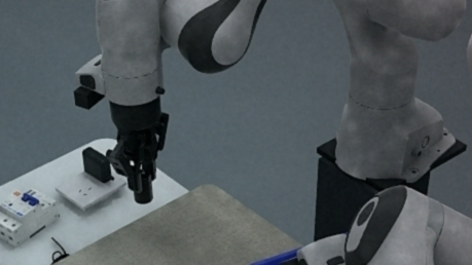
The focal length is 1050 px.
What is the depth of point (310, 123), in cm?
317.9
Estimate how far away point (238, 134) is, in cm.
317.0
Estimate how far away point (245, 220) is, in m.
1.67
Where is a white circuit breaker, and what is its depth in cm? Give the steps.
Pixel: (17, 223)
Opposite edges: (8, 195), (35, 234)
Size in the image = sqrt((35 - 8)^2 + (234 - 195)^2) = 47 px
True size ≈ 7.9 cm
Depth = focal length * true size / size in the image = 1050 * 7.9 / 47 = 176.5 cm
